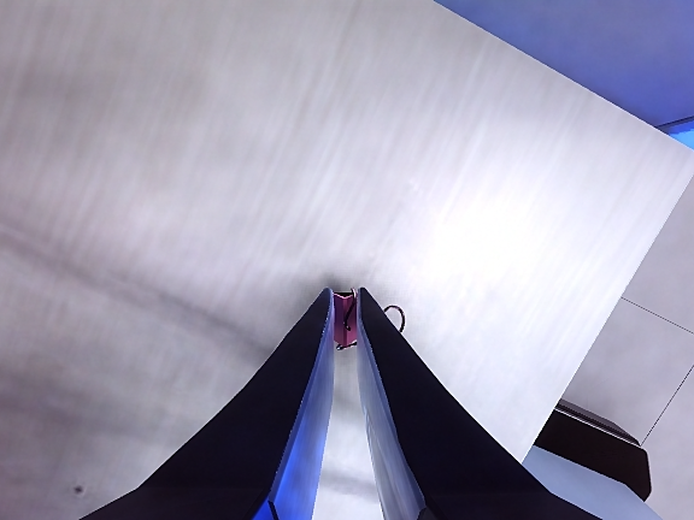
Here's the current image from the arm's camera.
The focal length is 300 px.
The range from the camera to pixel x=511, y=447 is 0.116 m.
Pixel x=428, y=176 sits 0.099 m from the camera.
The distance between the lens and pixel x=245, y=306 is 0.103 m.
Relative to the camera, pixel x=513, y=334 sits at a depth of 0.109 m.
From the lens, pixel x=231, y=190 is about 0.097 m away.
